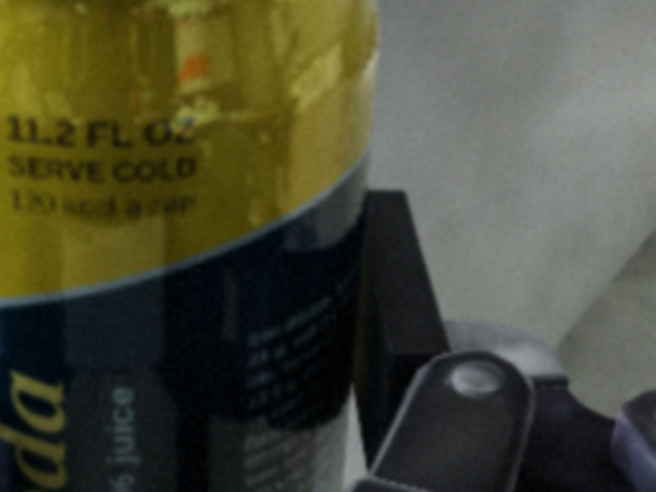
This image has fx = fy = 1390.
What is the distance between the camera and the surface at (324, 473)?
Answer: Approx. 16.5 centimeters
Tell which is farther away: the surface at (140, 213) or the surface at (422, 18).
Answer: The surface at (422, 18)
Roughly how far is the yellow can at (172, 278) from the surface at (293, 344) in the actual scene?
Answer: Approx. 1.9 centimeters
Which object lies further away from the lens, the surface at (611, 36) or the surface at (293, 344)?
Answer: The surface at (611, 36)
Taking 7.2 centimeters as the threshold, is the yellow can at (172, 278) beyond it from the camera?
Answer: Yep
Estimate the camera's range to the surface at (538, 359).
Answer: Approx. 14.9 centimeters
